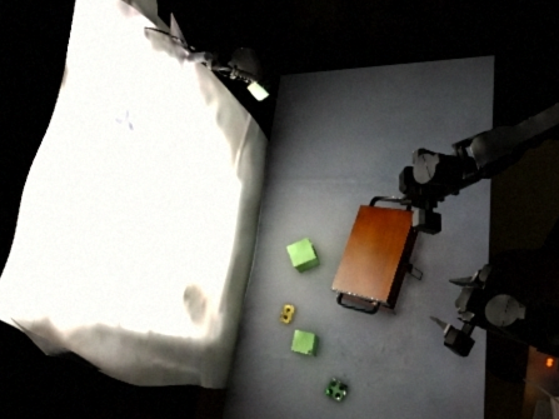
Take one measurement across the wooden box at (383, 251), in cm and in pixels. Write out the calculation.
Actual size ≈ 25.5 cm
Edges: (362, 312), (398, 209)
Size in the image = sqrt((398 - 362)^2 + (312 - 209)^2) = 109 px
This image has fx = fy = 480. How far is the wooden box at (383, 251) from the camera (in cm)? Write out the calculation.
Distance from the camera = focal length * actual size / size in the image = 480 * 25.5 / 109 = 112.3 cm
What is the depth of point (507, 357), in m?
1.515
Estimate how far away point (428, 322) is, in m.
1.130
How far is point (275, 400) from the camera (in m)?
1.195
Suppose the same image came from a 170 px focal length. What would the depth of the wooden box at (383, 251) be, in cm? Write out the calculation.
Distance from the camera = focal length * actual size / size in the image = 170 * 25.5 / 109 = 39.8 cm
